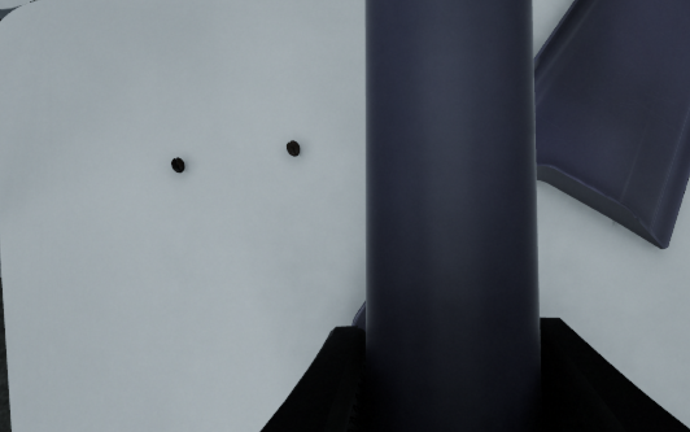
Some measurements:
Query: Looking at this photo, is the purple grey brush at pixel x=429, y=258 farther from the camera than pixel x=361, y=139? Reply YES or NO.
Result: NO
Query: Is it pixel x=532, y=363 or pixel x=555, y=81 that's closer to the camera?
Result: pixel x=532, y=363
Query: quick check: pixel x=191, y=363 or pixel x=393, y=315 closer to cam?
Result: pixel x=393, y=315
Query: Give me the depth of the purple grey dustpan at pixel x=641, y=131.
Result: 281 millimetres
